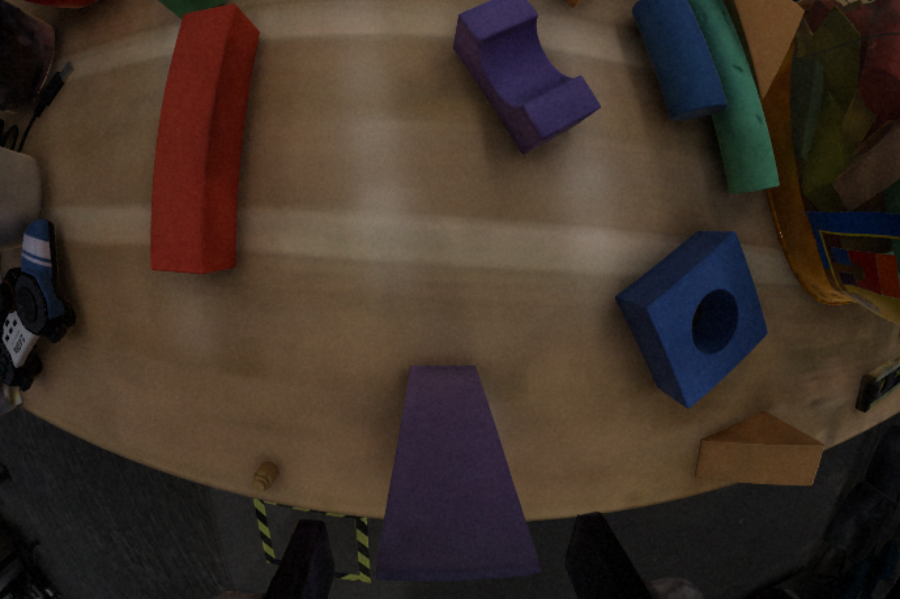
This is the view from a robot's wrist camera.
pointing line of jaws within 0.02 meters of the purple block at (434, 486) yep
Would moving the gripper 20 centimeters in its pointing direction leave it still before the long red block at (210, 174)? nope
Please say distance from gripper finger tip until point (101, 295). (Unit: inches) 11 inches
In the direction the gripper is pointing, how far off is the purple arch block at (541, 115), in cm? 9 centimeters
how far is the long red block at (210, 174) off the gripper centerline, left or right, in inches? 5 inches left
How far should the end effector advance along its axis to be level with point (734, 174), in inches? 4 inches
